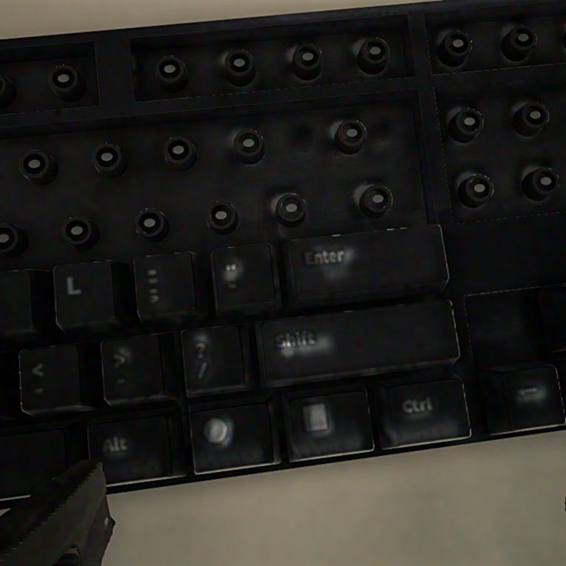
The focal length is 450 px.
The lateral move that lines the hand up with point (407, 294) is 2.2 cm right.
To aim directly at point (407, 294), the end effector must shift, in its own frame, up.
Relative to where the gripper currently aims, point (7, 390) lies 7.7 cm left and 0.5 cm up.
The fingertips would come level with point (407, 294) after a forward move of 4.1 cm.
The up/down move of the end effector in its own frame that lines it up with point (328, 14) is 9.3 cm up.
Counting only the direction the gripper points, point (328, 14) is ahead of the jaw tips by 7.7 cm.
